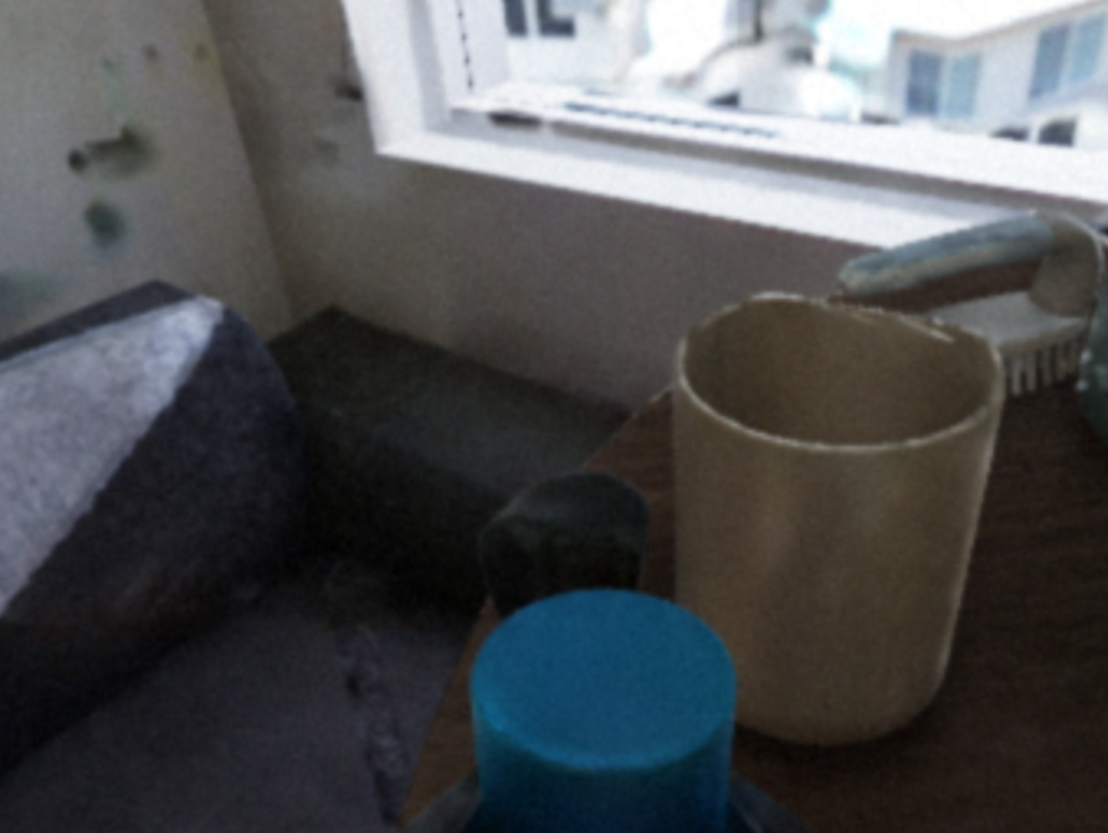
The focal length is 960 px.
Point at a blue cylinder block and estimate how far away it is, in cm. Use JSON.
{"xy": [575, 729], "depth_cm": 9.8}
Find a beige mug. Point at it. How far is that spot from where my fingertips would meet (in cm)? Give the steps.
Where the fingertips would meet: at (594, 795), depth: about 12.5 cm
Beige mug: at (808, 591), depth: about 22.9 cm
Ahead = object depth - fingertip depth = 22.9 - 12.5 = 10.4 cm
Right of the fingertips: about 5.2 cm
Down from the fingertips: about -1.1 cm
Total distance = sqrt(ahead^2 + right^2 + down^2) = sqrt(10.4^2 + 5.2^2 + (-1.1)^2) = 11.7 cm
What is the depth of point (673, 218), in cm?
112.7
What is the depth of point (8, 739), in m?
1.093
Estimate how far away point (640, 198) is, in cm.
115.2
